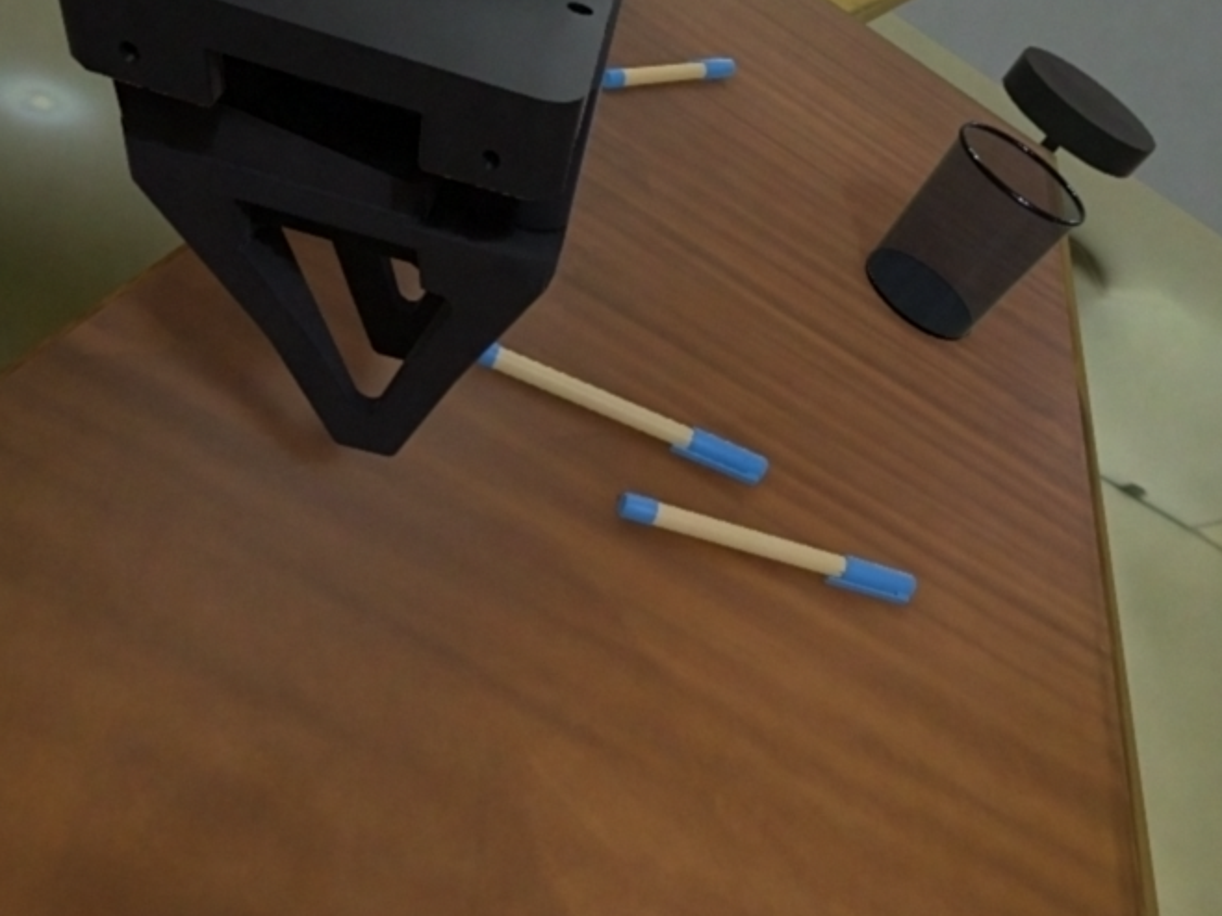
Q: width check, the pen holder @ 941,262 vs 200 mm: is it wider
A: no
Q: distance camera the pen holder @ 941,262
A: I'd say 506 mm.
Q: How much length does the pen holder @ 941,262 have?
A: Around 126 mm, longest side.
